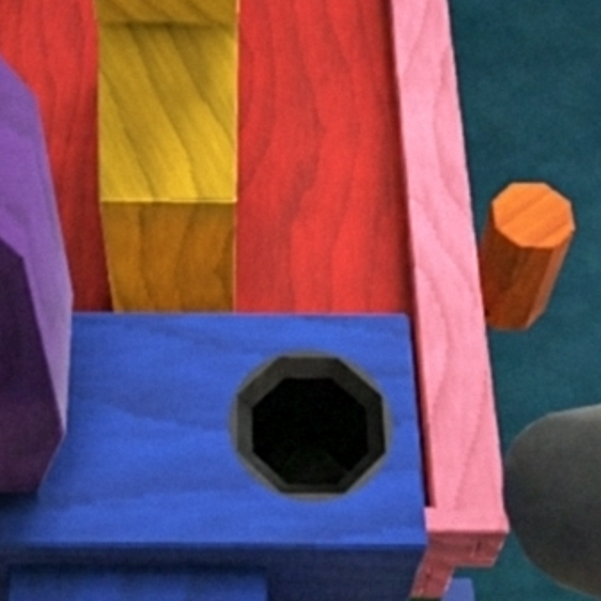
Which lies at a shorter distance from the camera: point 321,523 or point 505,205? point 321,523
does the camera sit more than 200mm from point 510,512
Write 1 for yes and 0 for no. 0
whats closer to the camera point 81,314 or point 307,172 point 81,314
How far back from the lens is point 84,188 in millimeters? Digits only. 191
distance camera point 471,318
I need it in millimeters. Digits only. 178
